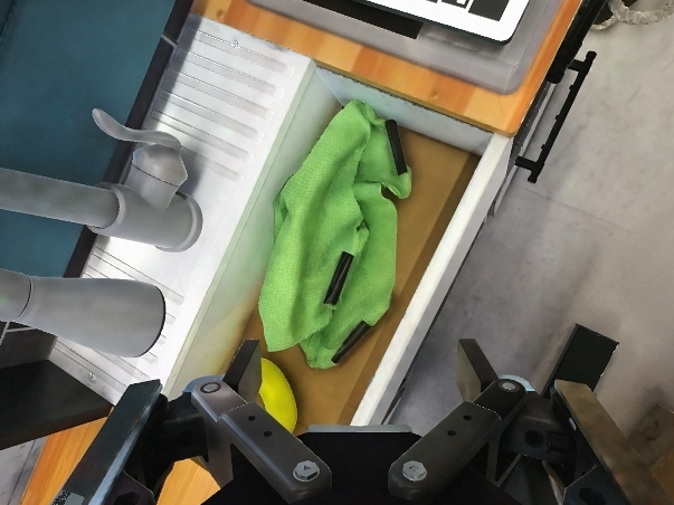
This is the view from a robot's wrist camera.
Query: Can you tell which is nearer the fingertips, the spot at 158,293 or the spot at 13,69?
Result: The spot at 158,293
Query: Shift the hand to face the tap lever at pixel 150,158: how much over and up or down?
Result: Left: 14.0 cm, up: 8.2 cm
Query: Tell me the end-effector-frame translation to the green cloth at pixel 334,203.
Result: Left: 2.1 cm, up: 3.8 cm, forward: 21.6 cm
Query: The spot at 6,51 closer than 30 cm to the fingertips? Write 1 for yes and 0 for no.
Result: 1
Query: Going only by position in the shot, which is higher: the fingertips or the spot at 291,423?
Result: The fingertips
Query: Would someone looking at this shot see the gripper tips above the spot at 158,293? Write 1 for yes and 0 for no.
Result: 0
